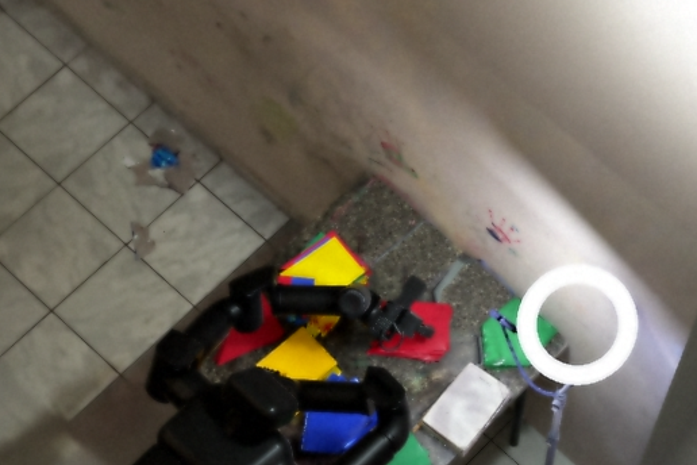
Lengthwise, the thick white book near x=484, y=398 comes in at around 21 cm.
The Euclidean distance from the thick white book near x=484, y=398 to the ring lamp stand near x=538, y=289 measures 52 cm.
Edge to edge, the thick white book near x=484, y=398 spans 14 cm.
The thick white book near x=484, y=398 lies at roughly 411 cm from the camera.
